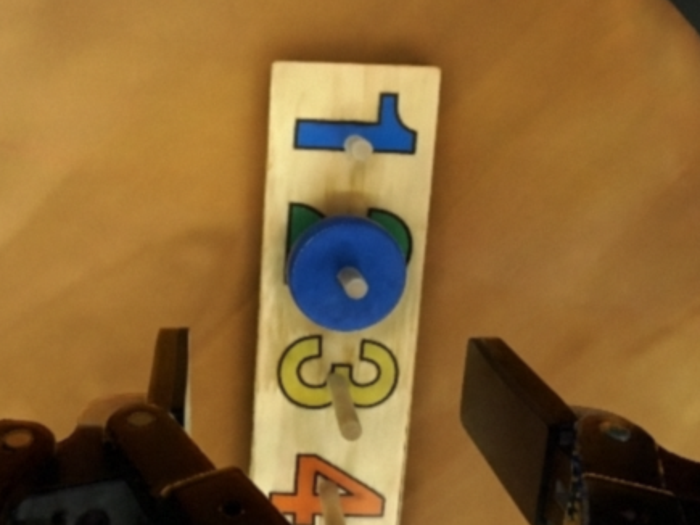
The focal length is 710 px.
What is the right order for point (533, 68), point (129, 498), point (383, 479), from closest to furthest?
point (129, 498)
point (533, 68)
point (383, 479)

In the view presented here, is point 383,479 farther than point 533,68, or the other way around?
point 383,479

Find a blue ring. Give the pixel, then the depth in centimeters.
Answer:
[325, 256], 22.8 centimeters

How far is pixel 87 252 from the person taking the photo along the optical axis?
9.21 inches

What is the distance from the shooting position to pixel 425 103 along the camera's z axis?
0.230 metres

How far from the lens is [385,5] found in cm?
23.0

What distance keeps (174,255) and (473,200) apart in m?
0.105

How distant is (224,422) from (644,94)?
0.606ft

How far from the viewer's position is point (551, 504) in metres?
0.138

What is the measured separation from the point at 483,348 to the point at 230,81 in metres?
0.121

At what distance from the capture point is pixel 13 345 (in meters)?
0.239

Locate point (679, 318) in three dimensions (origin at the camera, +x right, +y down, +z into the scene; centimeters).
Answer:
(11.4, 1.8, 28.4)

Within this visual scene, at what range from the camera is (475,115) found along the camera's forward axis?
247mm

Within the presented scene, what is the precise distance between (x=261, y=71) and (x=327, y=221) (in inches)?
2.13

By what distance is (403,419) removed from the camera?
10.30 inches

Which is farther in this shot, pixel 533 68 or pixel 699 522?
pixel 533 68

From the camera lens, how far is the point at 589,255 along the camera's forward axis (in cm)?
27.0

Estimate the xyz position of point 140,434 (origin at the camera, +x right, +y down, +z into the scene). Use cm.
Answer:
(-3.3, 2.6, 10.8)
